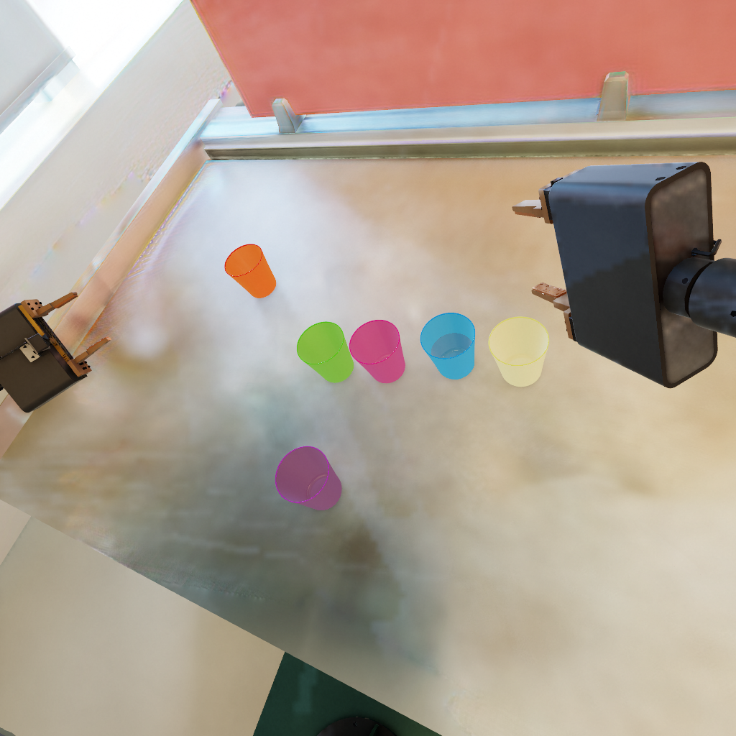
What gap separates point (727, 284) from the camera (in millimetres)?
273

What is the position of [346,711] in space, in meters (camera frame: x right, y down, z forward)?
(-0.045, 0.704, 1.028)

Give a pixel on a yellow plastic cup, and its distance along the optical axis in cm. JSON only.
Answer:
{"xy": [511, 339], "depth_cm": 72.8}

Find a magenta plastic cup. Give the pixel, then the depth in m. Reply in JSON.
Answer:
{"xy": [382, 350], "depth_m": 0.820}

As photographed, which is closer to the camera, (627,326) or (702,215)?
(702,215)

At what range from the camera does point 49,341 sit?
2.379 feet

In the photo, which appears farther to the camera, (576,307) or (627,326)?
(576,307)

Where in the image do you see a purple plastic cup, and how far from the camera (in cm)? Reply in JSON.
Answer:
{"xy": [302, 485], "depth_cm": 73.8}

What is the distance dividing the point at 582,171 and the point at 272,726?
1189 mm

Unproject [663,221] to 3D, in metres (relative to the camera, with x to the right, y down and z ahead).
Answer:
(0.172, -0.085, 0.291)

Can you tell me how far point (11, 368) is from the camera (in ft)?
2.434

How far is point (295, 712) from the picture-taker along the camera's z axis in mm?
1055

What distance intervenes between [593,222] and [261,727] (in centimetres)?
118.6

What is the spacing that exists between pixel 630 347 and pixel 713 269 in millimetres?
83

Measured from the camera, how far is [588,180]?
0.331m

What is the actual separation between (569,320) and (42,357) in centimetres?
73.0

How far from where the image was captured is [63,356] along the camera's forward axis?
0.766 metres

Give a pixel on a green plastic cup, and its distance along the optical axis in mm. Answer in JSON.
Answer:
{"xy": [330, 348], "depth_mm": 846}

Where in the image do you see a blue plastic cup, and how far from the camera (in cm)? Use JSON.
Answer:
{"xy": [453, 340], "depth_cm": 75.6}

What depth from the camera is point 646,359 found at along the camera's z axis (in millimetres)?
345

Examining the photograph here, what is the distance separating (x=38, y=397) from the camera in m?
0.753

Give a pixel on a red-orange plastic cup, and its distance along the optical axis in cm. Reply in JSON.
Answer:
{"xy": [256, 274], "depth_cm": 92.5}

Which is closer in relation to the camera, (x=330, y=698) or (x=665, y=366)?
(x=665, y=366)
